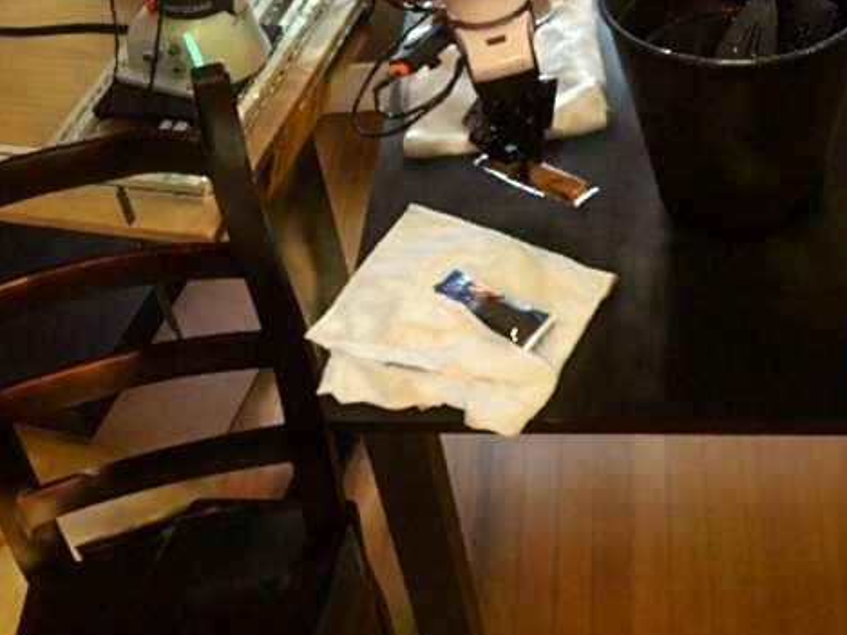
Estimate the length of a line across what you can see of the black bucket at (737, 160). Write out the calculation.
True size ≈ 24.9 cm
Opposite edges: (608, 27), (845, 102)
Apparent size = √((845 − 608)² + (102 − 27)²) = 249 px
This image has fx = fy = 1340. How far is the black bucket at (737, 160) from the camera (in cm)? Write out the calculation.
Distance = focal length × true size / apparent size = 1340 × 24.9 / 249 = 134.0 cm
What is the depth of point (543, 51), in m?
1.743
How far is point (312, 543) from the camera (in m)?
1.653
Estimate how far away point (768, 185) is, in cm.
138.5
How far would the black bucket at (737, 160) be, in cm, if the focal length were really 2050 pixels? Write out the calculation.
Distance = focal length × true size / apparent size = 2050 × 24.9 / 249 = 205.0 cm
